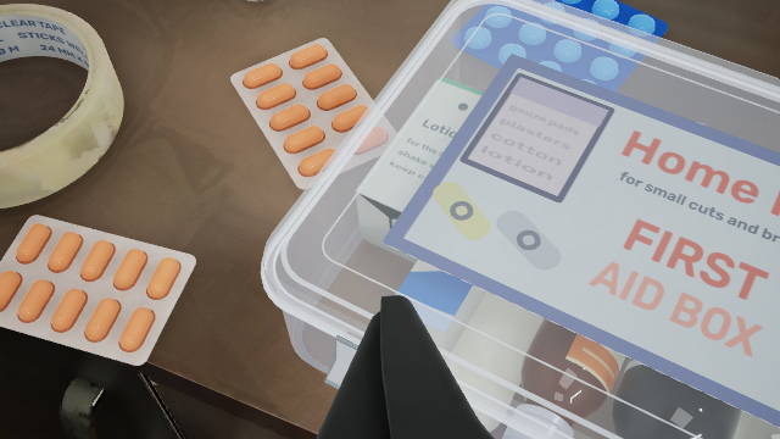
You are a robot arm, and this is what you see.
distance from fingertips to the orange pill strip at column 66, row 296: 25 cm.
lateral correction for the tape roll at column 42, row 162: Left 13 cm.
L/R of pixel column 99, row 142 w.r.t. gripper: Left.
fingertip-to-pixel column 7, row 267 distance: 27 cm.
